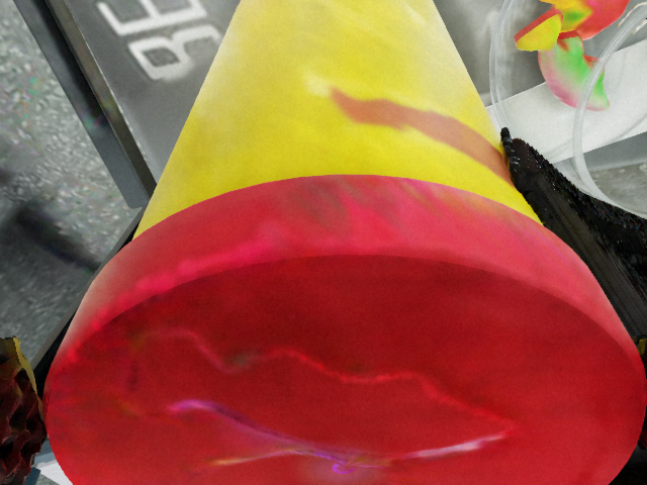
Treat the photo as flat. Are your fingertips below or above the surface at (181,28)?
below

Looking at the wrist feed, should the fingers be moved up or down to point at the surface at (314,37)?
up

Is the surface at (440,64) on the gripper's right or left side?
right

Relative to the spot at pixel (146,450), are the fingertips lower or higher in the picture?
higher

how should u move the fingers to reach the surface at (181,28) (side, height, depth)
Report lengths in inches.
left by 2.1 inches; up by 2.6 inches; forward by 5.3 inches

